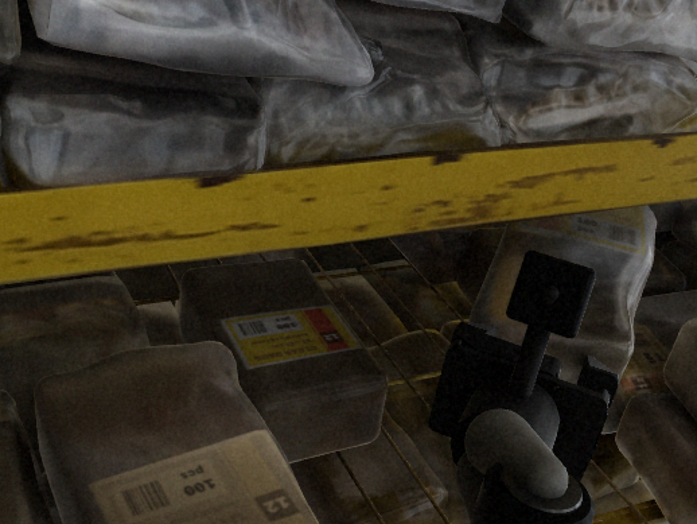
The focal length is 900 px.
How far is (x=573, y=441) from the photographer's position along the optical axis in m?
0.556

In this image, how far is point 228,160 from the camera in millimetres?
410

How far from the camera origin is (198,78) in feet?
1.356

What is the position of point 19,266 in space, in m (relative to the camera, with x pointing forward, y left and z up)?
(0.389, 0.143, -0.002)

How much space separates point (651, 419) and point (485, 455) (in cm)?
25.2

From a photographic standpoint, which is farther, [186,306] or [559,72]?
[186,306]

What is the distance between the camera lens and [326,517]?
0.726 meters

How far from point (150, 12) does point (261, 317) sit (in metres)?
0.378

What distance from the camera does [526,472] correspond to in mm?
455

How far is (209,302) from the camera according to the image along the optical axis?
0.716 meters

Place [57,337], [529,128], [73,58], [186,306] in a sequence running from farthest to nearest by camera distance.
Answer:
[186,306]
[57,337]
[529,128]
[73,58]

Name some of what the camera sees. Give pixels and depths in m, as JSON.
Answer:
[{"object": "pack", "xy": [678, 469], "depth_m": 0.665}]

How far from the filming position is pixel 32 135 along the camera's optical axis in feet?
1.202

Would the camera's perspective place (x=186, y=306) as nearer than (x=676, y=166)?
No

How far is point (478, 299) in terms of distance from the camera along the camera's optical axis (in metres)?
0.646

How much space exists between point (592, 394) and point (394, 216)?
0.178 meters

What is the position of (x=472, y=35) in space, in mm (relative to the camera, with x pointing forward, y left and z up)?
(496, -68, 124)

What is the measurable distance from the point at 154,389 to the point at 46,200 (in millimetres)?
141
